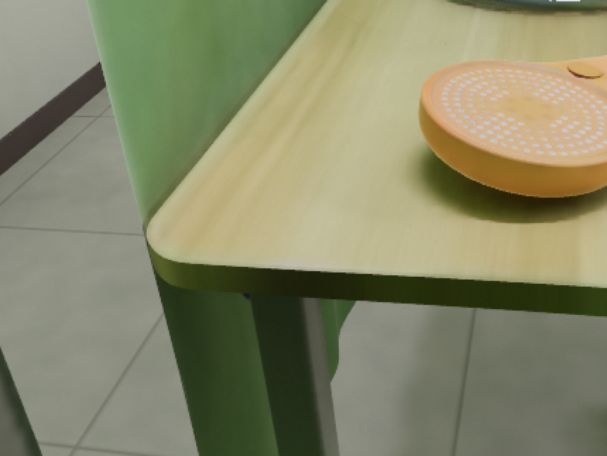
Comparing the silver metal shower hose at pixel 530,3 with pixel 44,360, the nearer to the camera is the silver metal shower hose at pixel 530,3.
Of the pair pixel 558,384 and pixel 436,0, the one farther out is pixel 558,384.
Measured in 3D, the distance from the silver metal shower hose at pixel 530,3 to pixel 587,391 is 0.81 metres.
